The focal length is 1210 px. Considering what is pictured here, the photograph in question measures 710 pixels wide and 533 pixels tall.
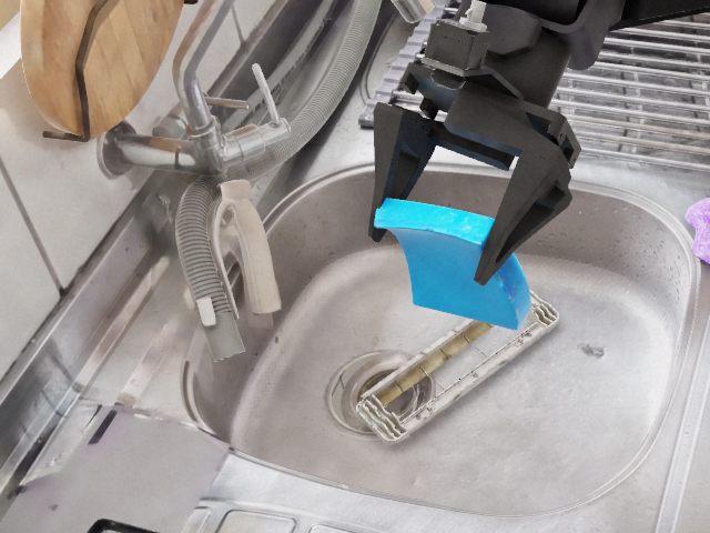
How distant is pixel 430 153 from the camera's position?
0.76 m

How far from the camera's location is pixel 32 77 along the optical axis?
798mm

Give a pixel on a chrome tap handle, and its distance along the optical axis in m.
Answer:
(270, 131), 0.951 m

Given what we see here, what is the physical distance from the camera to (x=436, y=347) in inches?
40.94

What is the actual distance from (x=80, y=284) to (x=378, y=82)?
0.37m

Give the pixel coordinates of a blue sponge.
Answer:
[437, 242]

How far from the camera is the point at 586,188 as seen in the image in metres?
1.01

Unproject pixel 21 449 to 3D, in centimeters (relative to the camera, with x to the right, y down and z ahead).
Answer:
(-24.5, 13.4, 89.0)

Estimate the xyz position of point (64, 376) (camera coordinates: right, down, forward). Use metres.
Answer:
(-0.223, 0.085, 0.928)

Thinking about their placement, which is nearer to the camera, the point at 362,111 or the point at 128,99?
the point at 128,99

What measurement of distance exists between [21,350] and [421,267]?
32.9cm

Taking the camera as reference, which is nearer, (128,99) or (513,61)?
(513,61)

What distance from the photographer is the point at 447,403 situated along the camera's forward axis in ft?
3.29

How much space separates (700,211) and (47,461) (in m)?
0.53

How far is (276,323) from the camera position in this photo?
1063 millimetres

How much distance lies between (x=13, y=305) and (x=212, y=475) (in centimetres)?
19.3

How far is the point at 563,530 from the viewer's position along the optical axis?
775 millimetres

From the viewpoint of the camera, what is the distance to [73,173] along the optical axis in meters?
0.93

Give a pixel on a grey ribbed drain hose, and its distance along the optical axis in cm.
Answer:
(194,258), 89.5 cm

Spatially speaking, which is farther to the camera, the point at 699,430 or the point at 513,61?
the point at 699,430
